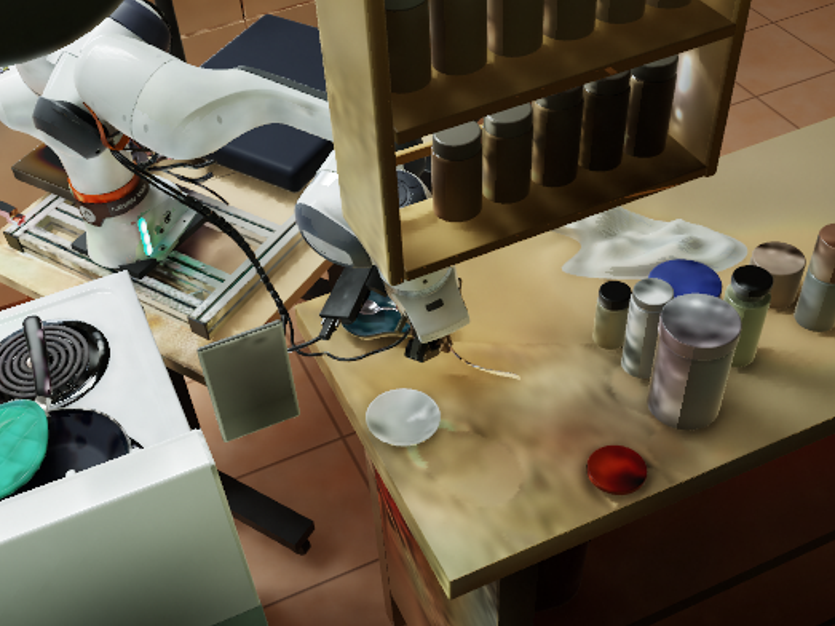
Q: please estimate depth for the silver-grey cylindrical container at (698, 348)
A: I'd estimate 1.19 m.
Q: Can you estimate how wide the red lid at (625, 470) actually is?
A: 0.08 m wide.
Q: In this image, is the silver-grey cylindrical container at (698, 348) narrower than 0.2 m? Answer yes or no.
A: yes
Q: How wide must the gripper open to fit around the small white dish at (419, 412)?
A: Probably around 0.10 m.
Q: So how long's the silver-grey cylindrical container at (698, 348)?
A: Around 0.18 m long.
